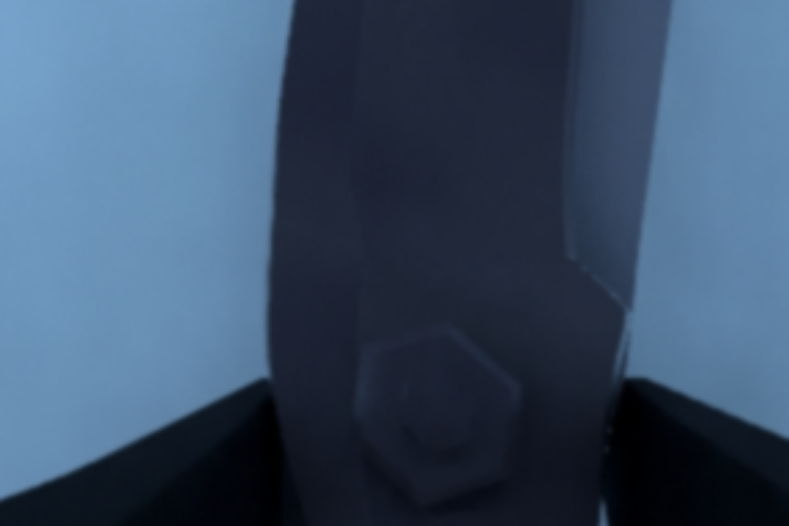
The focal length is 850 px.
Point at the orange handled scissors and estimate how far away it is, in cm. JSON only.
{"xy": [384, 335], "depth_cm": 6.9}
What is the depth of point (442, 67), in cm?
7.0
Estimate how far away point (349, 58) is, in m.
0.068
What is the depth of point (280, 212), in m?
0.069
